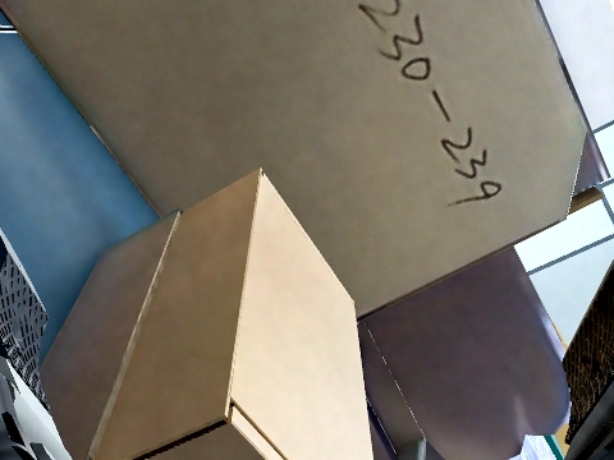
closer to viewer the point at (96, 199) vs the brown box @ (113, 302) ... brown box @ (113, 302)
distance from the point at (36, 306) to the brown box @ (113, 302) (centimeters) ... 18.9
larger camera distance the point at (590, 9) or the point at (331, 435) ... point at (590, 9)
